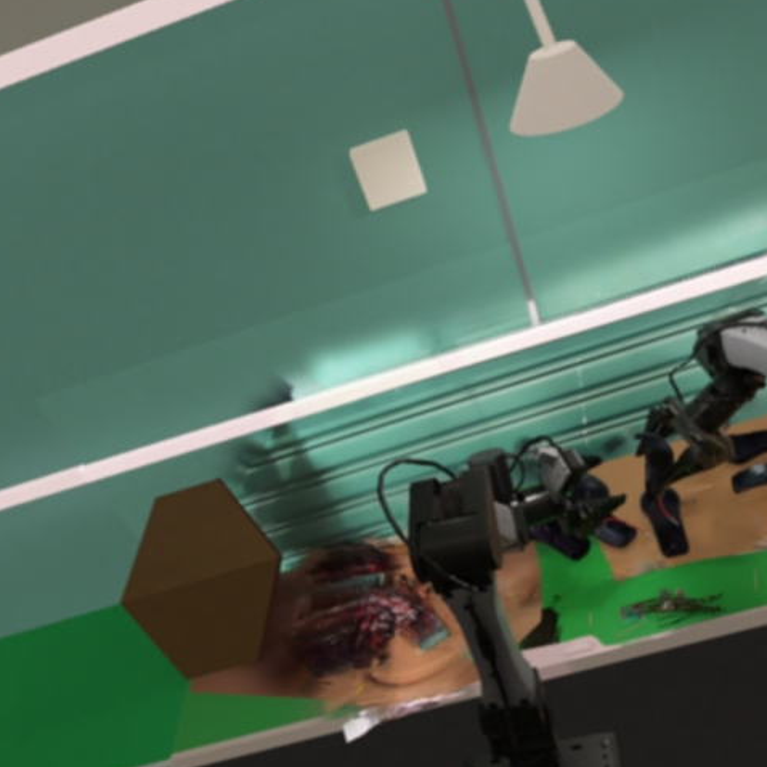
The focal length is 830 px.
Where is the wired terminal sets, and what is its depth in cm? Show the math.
Location: (631, 615)
Endpoints: (621, 607), (720, 607)
Apparent size = 720 − 621 = 99 px
True size ≈ 14.2 cm
Distance from the camera = focal length × true size ÷ apparent size = 830 × 14.2 ÷ 99 = 119.1 cm
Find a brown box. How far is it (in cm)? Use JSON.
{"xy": [190, 580], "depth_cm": 128.4}
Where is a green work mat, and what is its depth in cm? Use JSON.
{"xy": [576, 581], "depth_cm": 133.0}
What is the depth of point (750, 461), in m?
1.404
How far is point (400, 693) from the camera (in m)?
1.263
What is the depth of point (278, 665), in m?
1.388
